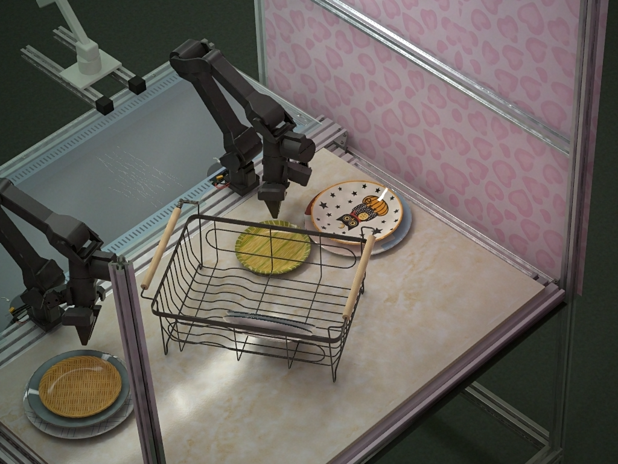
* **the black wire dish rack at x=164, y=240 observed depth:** 4.2 m
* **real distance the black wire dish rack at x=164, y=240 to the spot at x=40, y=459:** 0.5 m
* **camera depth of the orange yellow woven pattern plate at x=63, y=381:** 4.2 m
